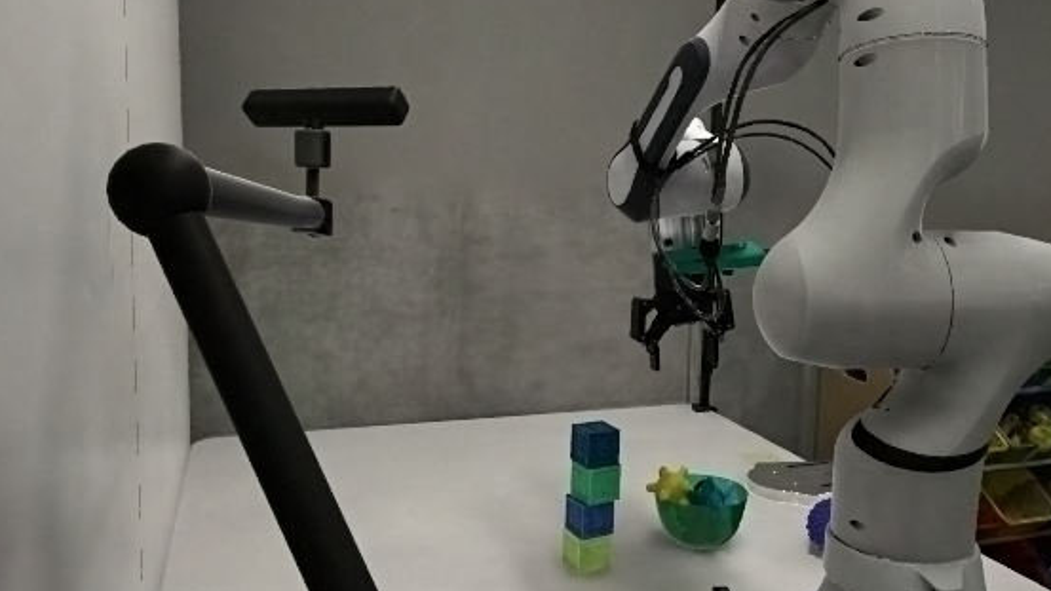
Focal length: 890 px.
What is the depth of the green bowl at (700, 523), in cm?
138.9
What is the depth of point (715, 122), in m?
2.126
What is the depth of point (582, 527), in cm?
130.5
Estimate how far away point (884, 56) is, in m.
0.675
